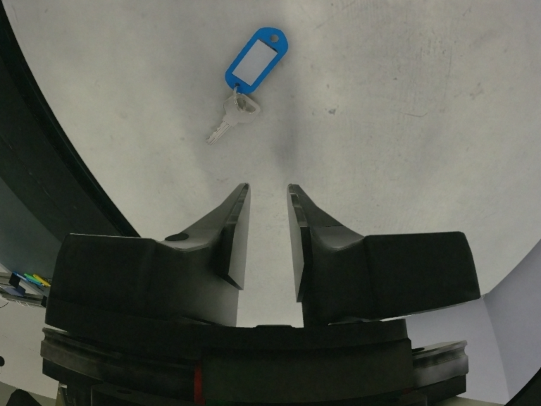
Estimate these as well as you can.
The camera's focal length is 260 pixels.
1. Depth to the blue keyring accessory at (x=249, y=80), please. (in inches)
6.1 inches
2. Which lies at a shorter distance from the camera: the spot at pixel (x=511, y=196) or the spot at pixel (x=393, y=69)?
the spot at pixel (x=393, y=69)
3. What distance is the silver key at (x=226, y=124) from the camera at, in inches?
7.2 inches
4. The spot at pixel (x=109, y=204) further away than the spot at pixel (x=99, y=124)?
yes
5. Would you say the spot at pixel (x=133, y=170) or the spot at pixel (x=53, y=49) is farther from the camera?
the spot at pixel (x=133, y=170)
6. Please tell me the depth of the spot at pixel (x=234, y=95) as seen from the camera. (in inches)
6.0 inches
